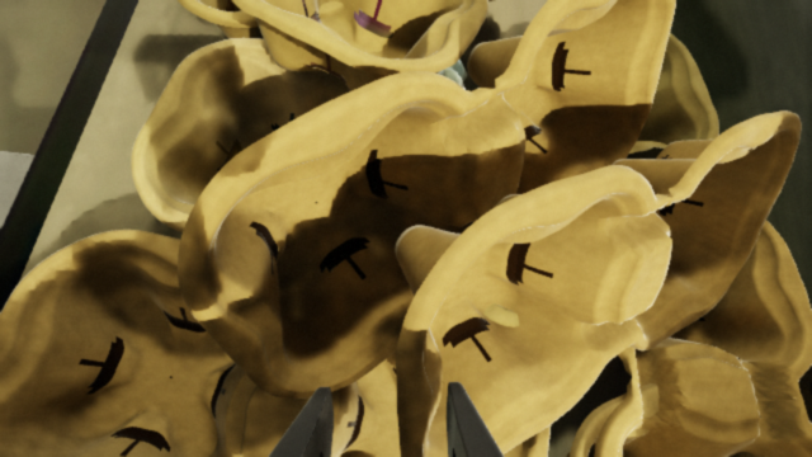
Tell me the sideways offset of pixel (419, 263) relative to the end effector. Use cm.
Right by 0.8 centimeters
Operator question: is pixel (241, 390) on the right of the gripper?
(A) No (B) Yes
A
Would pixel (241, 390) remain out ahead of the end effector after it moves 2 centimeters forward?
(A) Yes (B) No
A
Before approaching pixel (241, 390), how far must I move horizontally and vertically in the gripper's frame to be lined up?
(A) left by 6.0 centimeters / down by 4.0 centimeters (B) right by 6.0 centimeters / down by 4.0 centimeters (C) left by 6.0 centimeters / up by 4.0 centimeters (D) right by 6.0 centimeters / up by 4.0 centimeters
A
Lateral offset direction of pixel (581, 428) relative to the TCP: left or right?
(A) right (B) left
A
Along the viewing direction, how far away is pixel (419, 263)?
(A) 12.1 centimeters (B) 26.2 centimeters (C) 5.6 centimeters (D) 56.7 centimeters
A
